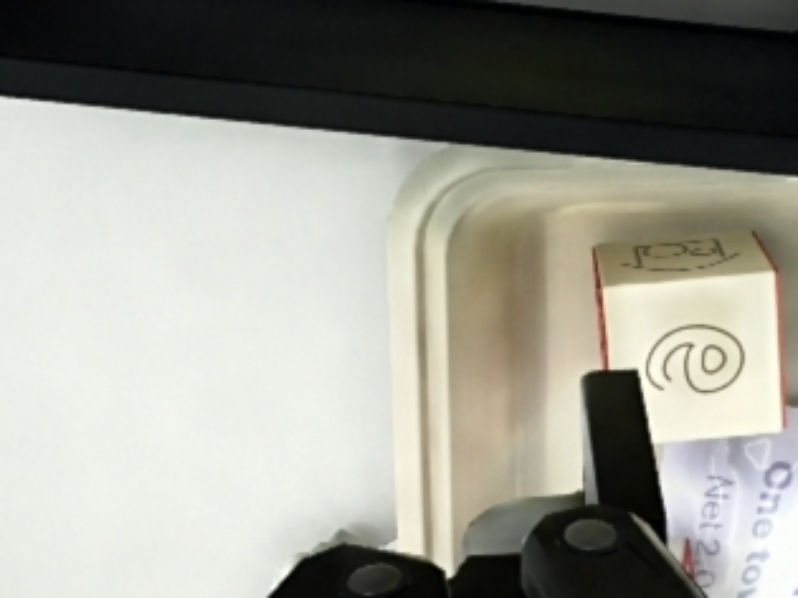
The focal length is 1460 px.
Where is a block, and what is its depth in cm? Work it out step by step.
Position in the image: (720, 305)
Endpoints: (600, 345), (782, 329)
Size in pixels = √((782 - 600)² + (345 - 329)²) = 183 px
Real size ≈ 3.1 cm
Depth = focal length × real size / size in pixels = 1460 × 3.1 / 183 = 24.7 cm
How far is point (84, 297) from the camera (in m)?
0.276
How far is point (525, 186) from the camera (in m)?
0.240
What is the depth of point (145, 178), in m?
0.269
